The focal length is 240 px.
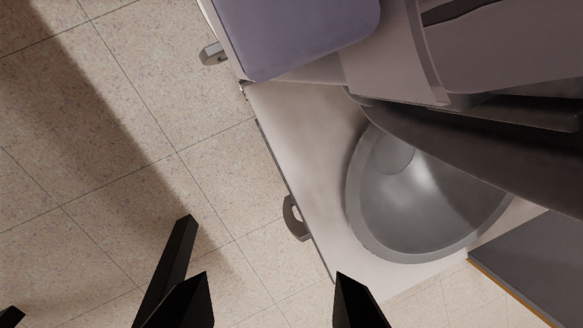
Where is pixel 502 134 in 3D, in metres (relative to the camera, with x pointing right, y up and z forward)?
(0.054, 0.008, 0.062)

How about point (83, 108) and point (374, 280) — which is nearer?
point (374, 280)

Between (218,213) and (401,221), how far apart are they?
1.769ft

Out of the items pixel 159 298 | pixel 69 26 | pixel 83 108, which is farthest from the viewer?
pixel 83 108

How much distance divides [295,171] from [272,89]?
61mm

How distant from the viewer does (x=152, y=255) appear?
2.206ft

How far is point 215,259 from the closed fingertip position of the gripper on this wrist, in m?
0.716

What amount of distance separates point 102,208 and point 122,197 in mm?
57

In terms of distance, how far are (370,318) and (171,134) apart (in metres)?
0.611

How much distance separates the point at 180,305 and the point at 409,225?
23.3cm

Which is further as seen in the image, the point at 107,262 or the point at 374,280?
the point at 107,262

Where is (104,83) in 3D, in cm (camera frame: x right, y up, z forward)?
(-40.2, 17.4, 51.5)

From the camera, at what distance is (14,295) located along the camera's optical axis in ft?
2.057

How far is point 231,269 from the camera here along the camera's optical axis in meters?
0.745

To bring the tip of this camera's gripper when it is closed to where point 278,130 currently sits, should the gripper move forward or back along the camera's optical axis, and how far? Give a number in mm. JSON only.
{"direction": "forward", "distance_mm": 83}

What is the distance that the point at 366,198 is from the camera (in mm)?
239

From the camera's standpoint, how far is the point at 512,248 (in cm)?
23.9

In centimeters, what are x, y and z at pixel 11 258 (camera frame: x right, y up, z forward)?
(-69.6, -23.5, 59.4)

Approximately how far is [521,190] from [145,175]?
68.3 cm

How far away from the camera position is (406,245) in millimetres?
222

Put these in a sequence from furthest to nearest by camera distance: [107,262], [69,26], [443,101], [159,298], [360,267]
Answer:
[107,262]
[69,26]
[159,298]
[360,267]
[443,101]

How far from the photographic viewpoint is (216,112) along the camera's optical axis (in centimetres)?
58.3

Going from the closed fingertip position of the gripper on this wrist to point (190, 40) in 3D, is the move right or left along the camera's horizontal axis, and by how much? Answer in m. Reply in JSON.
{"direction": "left", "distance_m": 0.213}

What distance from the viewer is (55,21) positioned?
18.32 inches

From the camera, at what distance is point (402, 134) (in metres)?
0.101

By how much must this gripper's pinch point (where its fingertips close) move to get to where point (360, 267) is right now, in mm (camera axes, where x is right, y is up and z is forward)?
(72, -52, 144)
